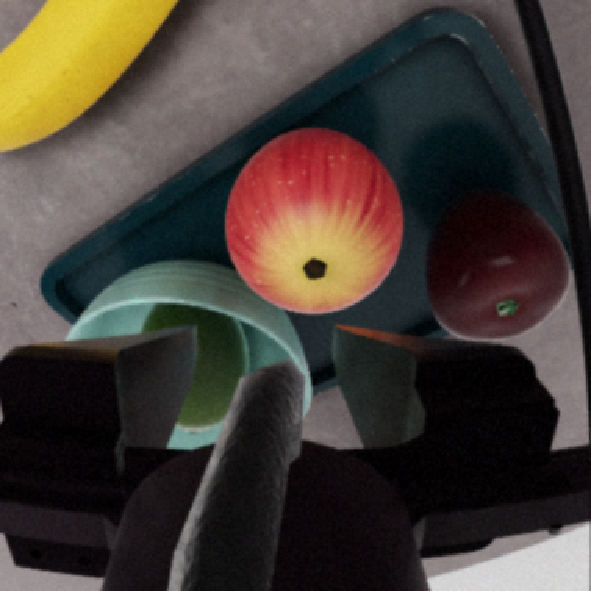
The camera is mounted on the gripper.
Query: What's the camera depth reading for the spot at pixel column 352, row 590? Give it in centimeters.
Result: The z-distance from the camera to the spot at pixel column 352, row 590 is 7.3 centimetres.
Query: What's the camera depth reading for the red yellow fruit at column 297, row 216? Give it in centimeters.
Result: The z-distance from the camera to the red yellow fruit at column 297, row 216 is 19.8 centimetres.
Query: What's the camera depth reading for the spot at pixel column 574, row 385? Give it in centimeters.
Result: The z-distance from the camera to the spot at pixel column 574, row 385 is 37.8 centimetres.
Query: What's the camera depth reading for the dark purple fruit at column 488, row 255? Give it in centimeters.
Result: The z-distance from the camera to the dark purple fruit at column 488, row 255 is 22.2 centimetres.
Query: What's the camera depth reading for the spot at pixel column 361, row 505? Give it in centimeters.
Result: The z-distance from the camera to the spot at pixel column 361, row 505 is 9.2 centimetres.
